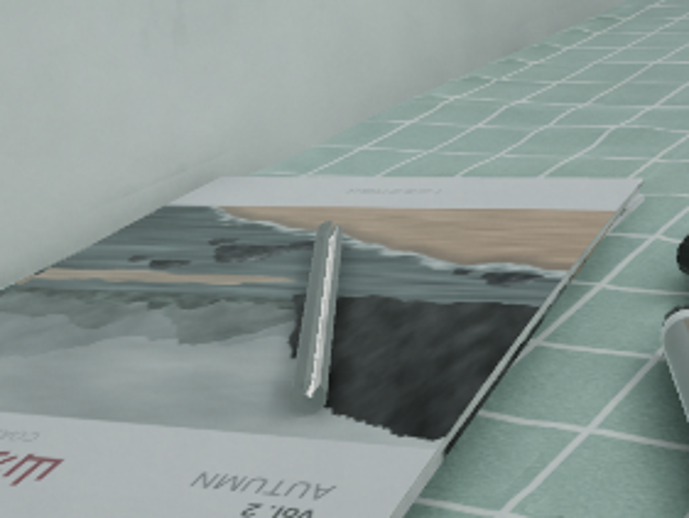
Point (425, 332) or point (143, 52): which one is nearer the camera? That's point (425, 332).
distance camera point (52, 190) That's 52.4 cm.
Depth ordering question: point (30, 295) in front of point (202, 362) relative to the camera? (yes/no) No.
is point (557, 1) nearer to camera compared to point (668, 60)
(yes/no) No.
How far from point (52, 190) is point (30, 295)? Around 8.4 cm.
